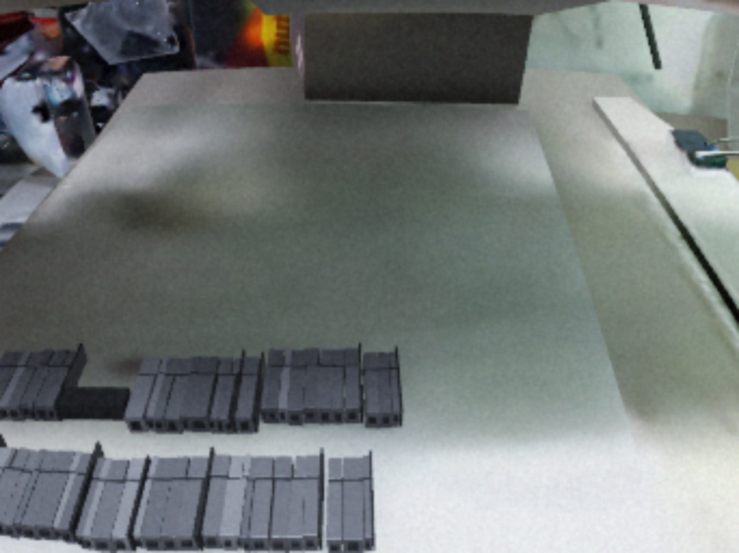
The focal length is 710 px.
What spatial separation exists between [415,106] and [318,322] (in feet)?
0.61

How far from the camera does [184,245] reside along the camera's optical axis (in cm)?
24.5

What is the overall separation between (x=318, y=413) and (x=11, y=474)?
0.249ft

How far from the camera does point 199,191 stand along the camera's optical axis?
280mm

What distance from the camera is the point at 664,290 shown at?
0.741 ft

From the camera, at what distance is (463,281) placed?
225mm

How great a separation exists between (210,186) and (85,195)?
5.4 cm

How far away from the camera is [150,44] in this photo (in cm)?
51.5

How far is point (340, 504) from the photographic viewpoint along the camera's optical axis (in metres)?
0.14

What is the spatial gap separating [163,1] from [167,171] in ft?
0.90

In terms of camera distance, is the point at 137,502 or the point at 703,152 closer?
the point at 137,502

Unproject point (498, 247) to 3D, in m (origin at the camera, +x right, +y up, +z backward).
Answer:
(0.044, 0.010, -0.243)

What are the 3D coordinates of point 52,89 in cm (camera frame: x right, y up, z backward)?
(-24.4, 14.3, -49.9)

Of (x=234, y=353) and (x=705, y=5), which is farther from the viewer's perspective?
(x=234, y=353)

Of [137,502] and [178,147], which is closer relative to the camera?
[137,502]

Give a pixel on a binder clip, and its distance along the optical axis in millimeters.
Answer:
(692, 147), 295 millimeters

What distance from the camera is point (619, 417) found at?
17.3 cm

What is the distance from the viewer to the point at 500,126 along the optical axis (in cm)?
33.8
